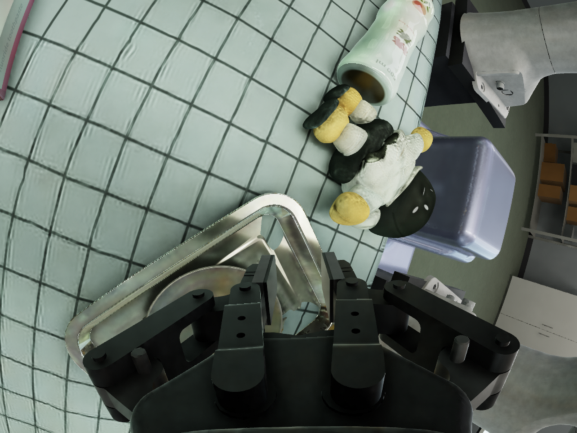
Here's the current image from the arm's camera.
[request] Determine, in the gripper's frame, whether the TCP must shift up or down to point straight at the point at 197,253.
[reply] Down.
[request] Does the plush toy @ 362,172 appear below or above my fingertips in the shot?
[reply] Above.
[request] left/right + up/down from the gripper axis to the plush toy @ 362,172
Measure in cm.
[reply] Right: 6 centimetres; up: 5 centimetres.
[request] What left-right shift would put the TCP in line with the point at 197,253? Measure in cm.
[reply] Left: 8 centimetres.
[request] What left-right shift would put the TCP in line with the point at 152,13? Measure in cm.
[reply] Left: 12 centimetres.
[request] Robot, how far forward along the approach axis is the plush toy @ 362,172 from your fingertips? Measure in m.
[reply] 0.11 metres.
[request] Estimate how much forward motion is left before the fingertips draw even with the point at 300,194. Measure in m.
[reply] 0.13 metres.
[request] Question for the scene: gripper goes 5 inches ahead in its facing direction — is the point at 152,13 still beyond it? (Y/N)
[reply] N.
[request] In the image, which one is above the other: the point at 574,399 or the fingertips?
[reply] The fingertips.
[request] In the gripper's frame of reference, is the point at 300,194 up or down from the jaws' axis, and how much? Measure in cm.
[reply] Up: 2 centimetres.
